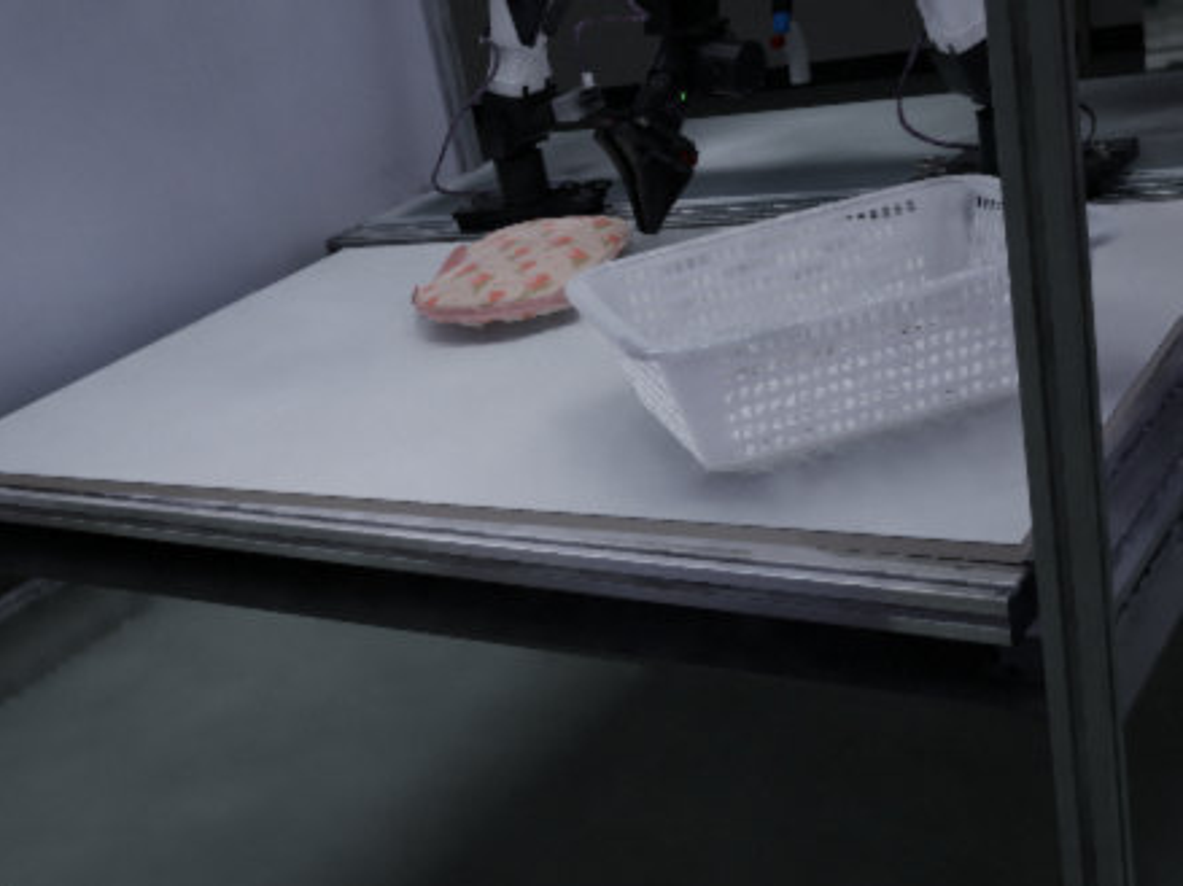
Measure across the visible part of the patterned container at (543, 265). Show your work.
Actual size ≈ 23.2 cm
Edges: (412, 295), (622, 248)
Size in the image = sqrt((622 - 412)^2 + (295 - 248)^2) = 215 px
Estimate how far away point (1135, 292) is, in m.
1.22
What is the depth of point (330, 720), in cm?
246.5
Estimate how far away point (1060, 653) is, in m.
0.81
